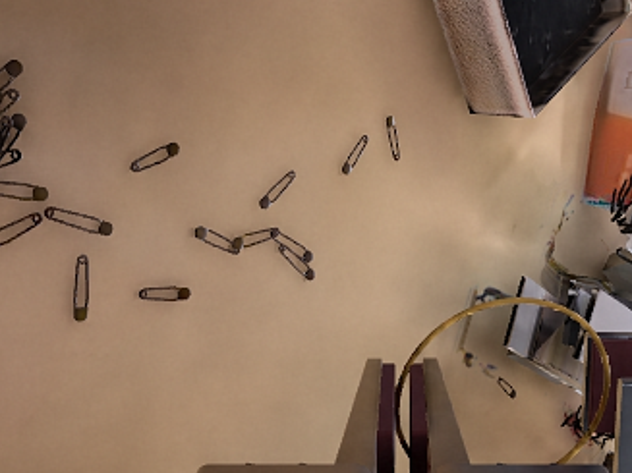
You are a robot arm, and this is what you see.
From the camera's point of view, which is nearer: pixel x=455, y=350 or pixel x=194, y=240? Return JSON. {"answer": "pixel x=194, y=240"}
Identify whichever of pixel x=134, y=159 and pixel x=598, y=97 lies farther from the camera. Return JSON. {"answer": "pixel x=598, y=97"}
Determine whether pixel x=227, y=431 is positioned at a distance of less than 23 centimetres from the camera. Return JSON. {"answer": false}
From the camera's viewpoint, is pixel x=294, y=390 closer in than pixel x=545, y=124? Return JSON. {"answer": true}
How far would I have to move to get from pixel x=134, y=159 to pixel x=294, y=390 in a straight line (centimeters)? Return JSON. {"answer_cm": 11.1}
